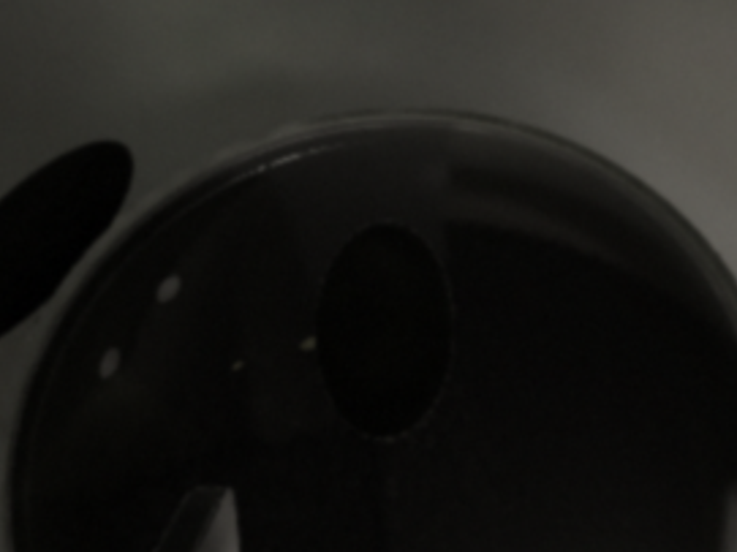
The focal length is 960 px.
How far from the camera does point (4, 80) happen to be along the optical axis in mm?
528

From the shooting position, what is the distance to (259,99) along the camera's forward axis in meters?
0.506

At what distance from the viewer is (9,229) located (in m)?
0.339

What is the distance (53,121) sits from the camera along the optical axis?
1.673ft

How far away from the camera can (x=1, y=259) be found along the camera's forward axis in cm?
33.4

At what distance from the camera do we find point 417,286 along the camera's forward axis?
0.249 meters

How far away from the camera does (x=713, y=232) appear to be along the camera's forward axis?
0.437m

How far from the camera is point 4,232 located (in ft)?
1.109

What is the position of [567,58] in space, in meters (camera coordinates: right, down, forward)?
(0.107, -0.117, 0.502)

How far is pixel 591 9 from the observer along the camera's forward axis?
0.519 m
